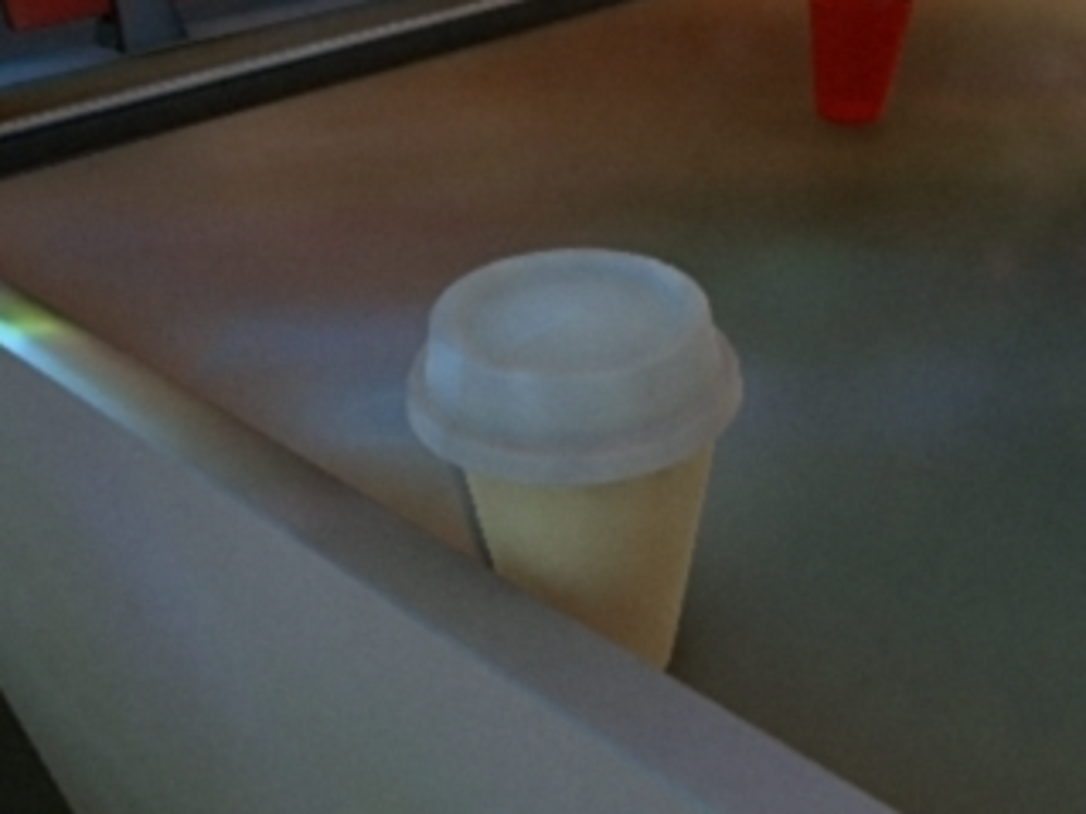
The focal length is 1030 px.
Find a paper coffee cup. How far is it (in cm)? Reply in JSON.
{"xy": [560, 383], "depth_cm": 25.5}
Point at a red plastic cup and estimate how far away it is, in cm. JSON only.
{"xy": [842, 18], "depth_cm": 74.5}
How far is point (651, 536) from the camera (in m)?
0.293
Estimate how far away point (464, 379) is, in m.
0.264
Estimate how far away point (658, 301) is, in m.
0.295
